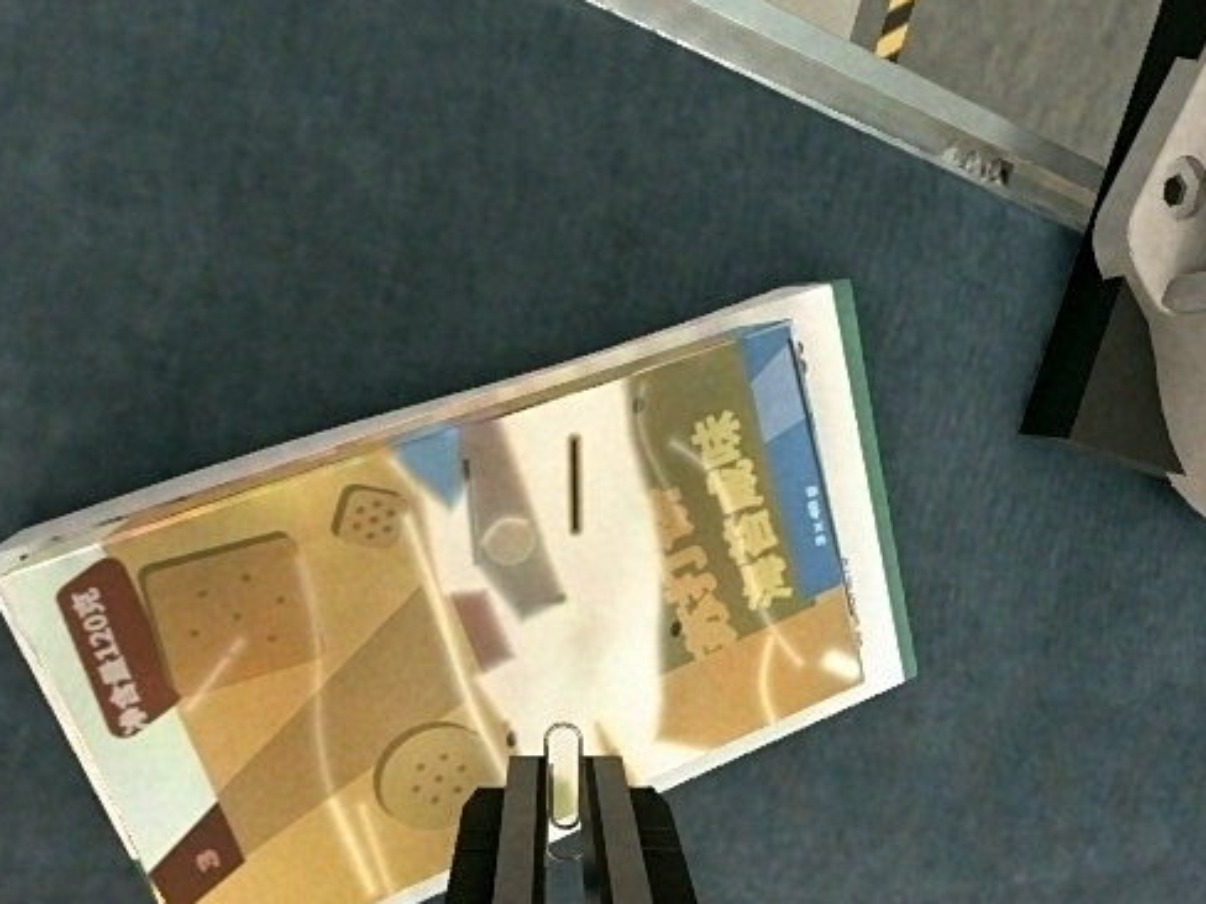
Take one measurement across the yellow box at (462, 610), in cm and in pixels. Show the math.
Actual span ≈ 15.5 cm
Endpoints: (98, 775), (820, 449)
Apparent span = √((820 - 98)² + (775 - 449)²) = 792 px
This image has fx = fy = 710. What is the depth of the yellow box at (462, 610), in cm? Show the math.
Depth = focal length · actual span / apparent span = 710 · 15.5 / 792 = 13.9 cm
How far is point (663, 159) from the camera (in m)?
0.18
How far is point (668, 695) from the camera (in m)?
0.15
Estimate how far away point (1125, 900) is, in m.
0.27
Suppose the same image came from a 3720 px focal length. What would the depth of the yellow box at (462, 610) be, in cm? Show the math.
Depth = focal length · actual span / apparent span = 3720 · 15.5 / 792 = 72.8 cm
